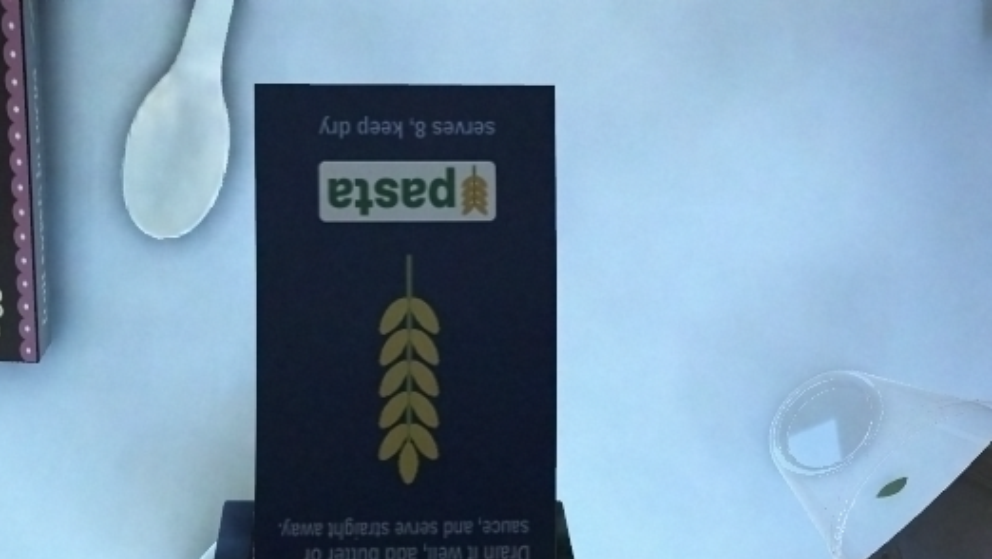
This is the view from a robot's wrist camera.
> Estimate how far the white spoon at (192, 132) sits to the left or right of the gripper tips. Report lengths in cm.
left: 6.7 centimeters
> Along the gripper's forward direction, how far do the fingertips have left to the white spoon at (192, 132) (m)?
0.167 meters
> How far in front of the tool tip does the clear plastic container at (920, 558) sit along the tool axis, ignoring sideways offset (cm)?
12.2 centimeters
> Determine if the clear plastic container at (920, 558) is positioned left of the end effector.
no
